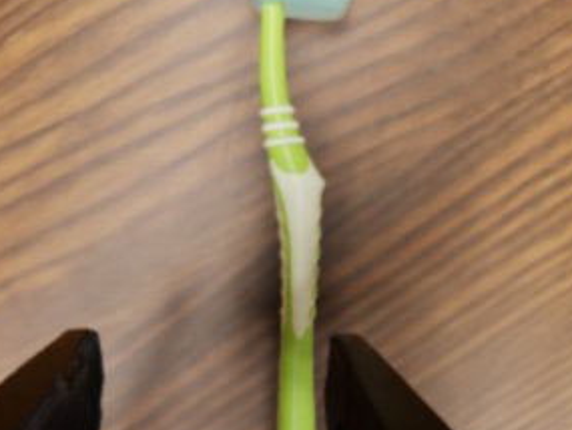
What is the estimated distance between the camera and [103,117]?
0.507 ft

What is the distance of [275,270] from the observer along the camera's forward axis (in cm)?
15.6

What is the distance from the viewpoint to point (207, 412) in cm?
15.5

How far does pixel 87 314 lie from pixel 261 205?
49mm

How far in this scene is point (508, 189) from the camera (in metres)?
0.16

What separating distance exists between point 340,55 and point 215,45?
0.097ft

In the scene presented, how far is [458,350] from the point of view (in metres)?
0.16

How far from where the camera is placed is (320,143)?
15.7 cm

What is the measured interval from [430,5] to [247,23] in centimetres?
4.3

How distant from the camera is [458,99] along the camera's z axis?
6.22 inches

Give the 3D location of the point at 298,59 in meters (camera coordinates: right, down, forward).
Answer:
(0.003, -0.037, 0.157)

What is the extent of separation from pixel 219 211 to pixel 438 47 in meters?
0.07

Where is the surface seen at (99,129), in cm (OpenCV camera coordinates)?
(-4.5, -2.0, 15.5)

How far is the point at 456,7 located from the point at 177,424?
119 millimetres

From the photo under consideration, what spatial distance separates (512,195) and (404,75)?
0.04 meters

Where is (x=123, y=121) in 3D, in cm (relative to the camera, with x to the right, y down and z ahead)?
(-3.9, -2.2, 15.5)

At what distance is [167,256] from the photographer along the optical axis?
155 millimetres

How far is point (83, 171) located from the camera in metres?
0.15
